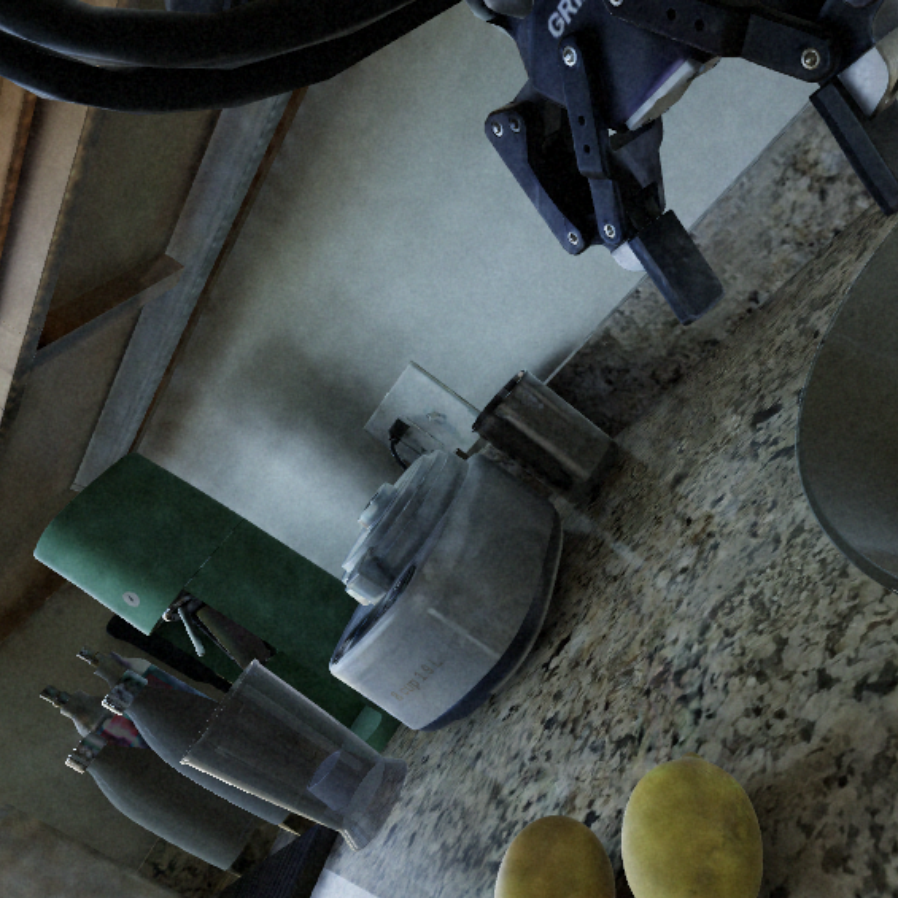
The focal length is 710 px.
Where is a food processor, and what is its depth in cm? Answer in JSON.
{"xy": [471, 579], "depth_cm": 59.1}
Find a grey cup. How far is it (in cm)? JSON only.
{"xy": [538, 442], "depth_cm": 73.6}
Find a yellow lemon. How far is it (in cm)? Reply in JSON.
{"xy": [696, 844], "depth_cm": 25.9}
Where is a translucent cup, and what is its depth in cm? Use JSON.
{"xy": [267, 736], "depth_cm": 63.2}
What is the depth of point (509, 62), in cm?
64.5
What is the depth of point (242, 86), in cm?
7.8
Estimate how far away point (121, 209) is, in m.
0.593
